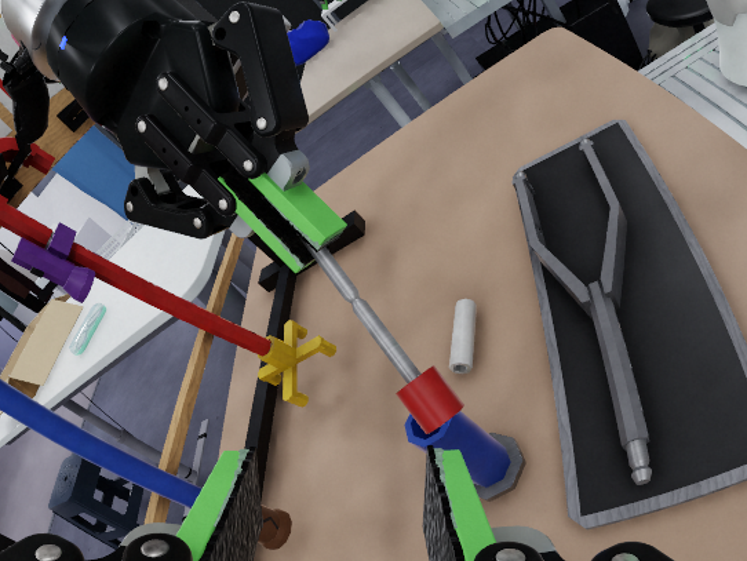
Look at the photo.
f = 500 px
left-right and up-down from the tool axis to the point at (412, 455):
right: 1.7 inches, down: 4.6 inches
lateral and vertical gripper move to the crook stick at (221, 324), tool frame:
left: 4.5 inches, down: 1.1 inches
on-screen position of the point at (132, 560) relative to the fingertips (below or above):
below
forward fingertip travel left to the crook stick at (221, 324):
11.5 inches
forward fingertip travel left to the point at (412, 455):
9.3 inches
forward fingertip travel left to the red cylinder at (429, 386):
2.9 inches
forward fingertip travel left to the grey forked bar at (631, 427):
4.8 inches
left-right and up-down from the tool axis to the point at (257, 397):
left: 4.1 inches, down: 5.0 inches
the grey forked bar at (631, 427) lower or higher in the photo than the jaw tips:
higher
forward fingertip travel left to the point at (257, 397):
14.8 inches
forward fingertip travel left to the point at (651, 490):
4.1 inches
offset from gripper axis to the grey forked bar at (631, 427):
right: 6.2 inches, down: 2.0 inches
